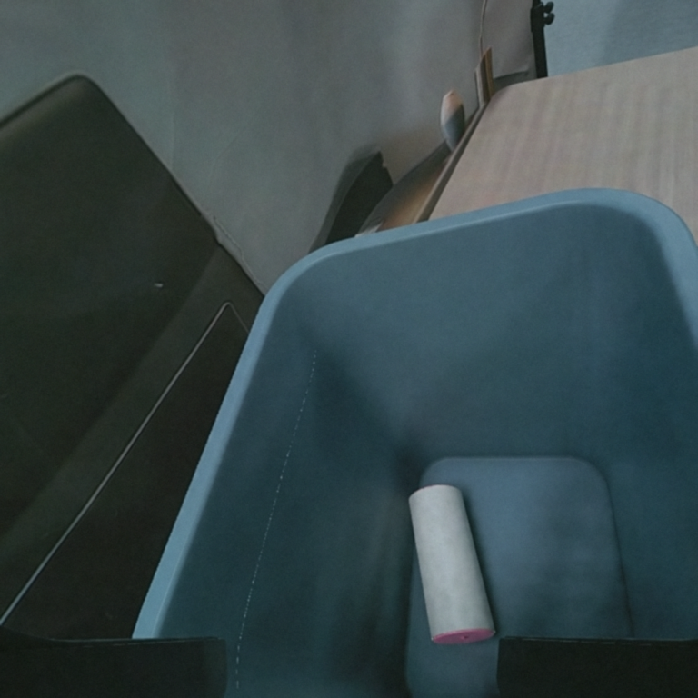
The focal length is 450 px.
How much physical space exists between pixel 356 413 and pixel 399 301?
3.49 inches

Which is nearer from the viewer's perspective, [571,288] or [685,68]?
[571,288]

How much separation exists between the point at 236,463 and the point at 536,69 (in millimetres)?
989

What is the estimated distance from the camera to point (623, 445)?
27.5cm

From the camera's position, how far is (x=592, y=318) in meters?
0.25

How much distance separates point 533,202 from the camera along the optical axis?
215 millimetres

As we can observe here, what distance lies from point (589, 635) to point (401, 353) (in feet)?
0.73

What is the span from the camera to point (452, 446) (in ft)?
1.29

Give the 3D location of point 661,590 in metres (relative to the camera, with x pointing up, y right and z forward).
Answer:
(-0.113, 0.146, 0.210)

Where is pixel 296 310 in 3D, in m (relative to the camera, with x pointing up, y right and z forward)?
(0.023, -0.031, 0.263)

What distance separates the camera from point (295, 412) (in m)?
0.25

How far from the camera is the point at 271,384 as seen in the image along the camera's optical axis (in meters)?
0.23

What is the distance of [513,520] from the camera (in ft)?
1.17

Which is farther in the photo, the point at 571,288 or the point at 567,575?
the point at 567,575

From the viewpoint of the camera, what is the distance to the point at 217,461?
0.19 m

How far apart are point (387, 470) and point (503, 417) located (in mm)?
98

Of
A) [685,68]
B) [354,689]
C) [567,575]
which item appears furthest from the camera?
[685,68]
